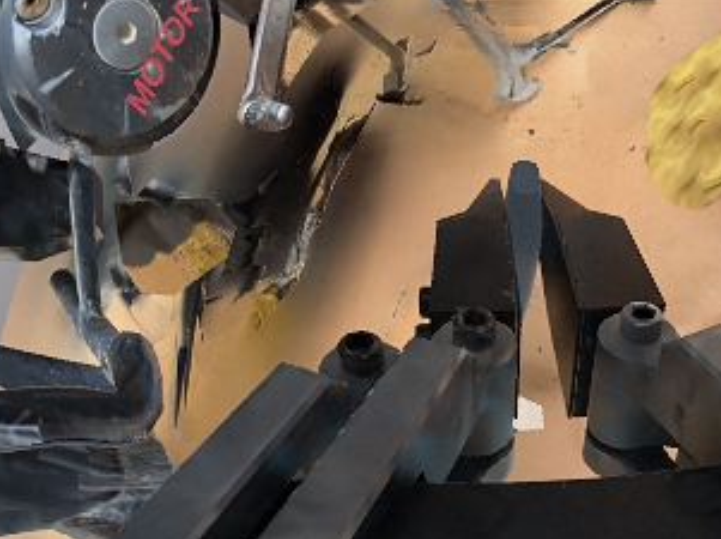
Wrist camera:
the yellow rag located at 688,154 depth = 17.4 in
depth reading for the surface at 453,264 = 3.4 in
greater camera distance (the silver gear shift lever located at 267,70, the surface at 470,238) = the silver gear shift lever located at 267,70
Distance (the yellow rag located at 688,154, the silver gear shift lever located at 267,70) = 13.4 in
